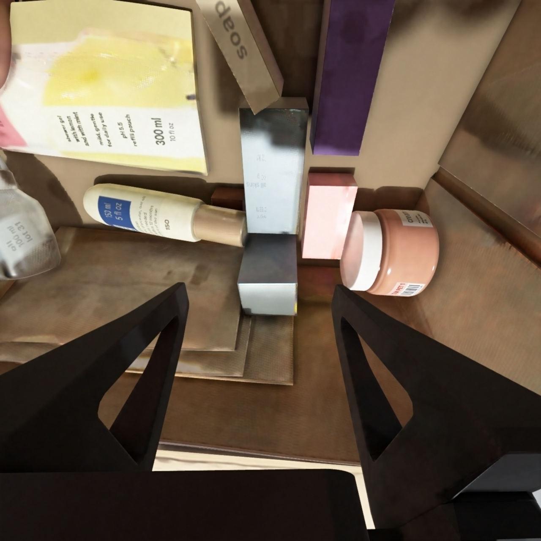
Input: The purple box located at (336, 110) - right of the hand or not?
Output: yes
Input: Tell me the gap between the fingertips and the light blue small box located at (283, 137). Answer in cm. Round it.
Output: 14 centimetres
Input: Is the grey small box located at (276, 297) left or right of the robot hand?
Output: right
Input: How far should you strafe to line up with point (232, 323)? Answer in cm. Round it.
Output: 3 centimetres left
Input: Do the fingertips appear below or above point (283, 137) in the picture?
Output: below
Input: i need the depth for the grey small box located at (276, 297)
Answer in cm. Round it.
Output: 23 centimetres
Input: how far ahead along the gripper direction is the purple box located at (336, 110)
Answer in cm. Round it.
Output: 13 centimetres
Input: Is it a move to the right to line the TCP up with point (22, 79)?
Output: no
